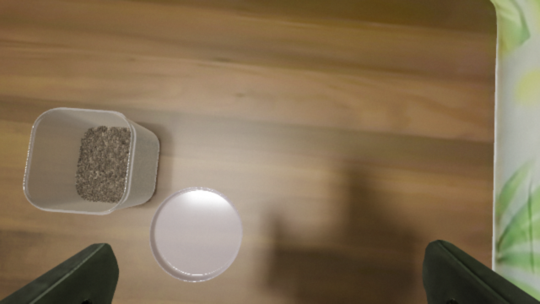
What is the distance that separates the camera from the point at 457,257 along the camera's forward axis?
0.251 ft

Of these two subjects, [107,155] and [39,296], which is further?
[107,155]

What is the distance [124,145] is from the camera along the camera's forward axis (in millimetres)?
305

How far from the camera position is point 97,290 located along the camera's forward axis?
3.17 inches

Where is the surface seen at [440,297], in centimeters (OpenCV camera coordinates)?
(4.6, 4.0, 8.1)

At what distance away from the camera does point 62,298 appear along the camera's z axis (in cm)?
6.7

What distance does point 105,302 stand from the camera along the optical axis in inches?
3.31

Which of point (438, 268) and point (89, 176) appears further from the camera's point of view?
point (89, 176)

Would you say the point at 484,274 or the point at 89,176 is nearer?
the point at 484,274

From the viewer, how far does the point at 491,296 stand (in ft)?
0.206

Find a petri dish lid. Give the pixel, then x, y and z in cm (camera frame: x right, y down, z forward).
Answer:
(204,226), at (-6.7, 7.7, 30.6)

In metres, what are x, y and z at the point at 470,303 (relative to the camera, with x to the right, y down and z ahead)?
(0.047, 0.035, 0.069)

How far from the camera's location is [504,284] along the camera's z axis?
6.6 cm

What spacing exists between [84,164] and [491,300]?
0.337 m

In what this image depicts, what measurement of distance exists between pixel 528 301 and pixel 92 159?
13.37 inches

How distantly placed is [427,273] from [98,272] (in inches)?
3.70

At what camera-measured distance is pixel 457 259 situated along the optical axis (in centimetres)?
7.6
